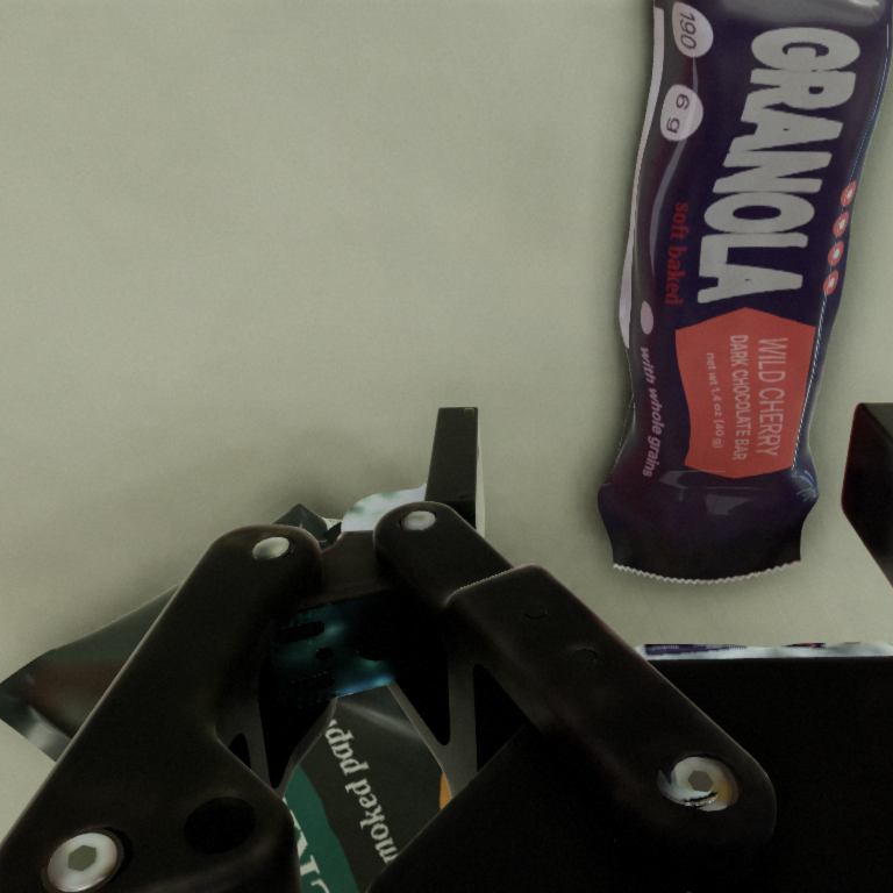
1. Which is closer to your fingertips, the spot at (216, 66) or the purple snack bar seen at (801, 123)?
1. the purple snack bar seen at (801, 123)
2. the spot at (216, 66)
1.
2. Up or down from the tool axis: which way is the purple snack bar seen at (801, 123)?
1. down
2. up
2.
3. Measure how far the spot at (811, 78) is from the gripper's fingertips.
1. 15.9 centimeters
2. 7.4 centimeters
2.
